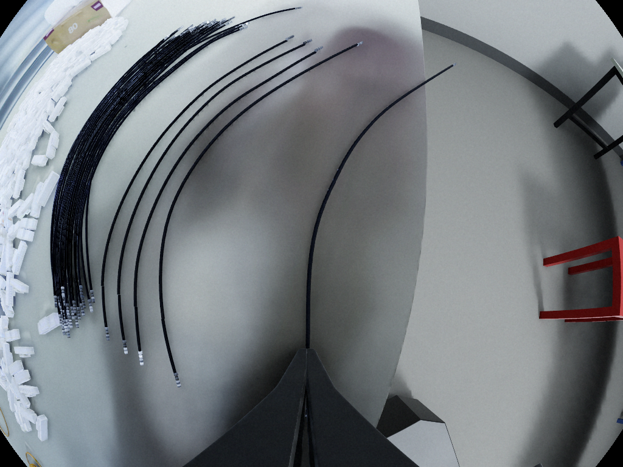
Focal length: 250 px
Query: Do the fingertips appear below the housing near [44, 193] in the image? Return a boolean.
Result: true
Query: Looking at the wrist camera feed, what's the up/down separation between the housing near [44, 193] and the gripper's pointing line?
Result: up 0.076m
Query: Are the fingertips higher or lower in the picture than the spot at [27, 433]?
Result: higher
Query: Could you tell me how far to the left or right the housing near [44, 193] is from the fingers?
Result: left 0.204m
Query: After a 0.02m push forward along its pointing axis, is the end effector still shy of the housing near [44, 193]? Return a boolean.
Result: true
